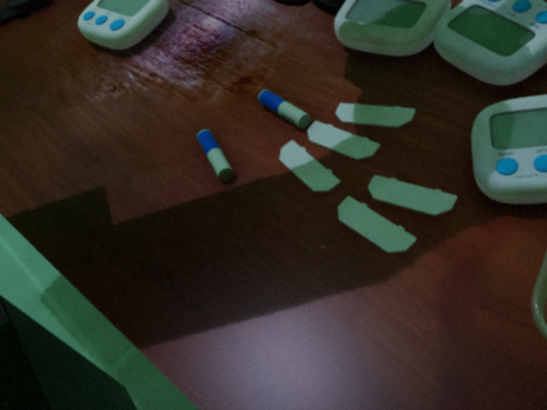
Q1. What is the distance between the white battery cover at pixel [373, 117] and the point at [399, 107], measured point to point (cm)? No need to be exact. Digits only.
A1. 2

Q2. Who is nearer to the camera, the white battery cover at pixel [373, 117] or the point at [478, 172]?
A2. point at [478, 172]

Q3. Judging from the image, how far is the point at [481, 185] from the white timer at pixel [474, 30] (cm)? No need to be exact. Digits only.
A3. 12

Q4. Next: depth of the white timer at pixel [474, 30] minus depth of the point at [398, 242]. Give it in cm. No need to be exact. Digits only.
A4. 5

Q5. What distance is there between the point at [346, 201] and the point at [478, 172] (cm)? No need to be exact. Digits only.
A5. 8

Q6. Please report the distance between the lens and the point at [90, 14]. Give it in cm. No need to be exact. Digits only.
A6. 55

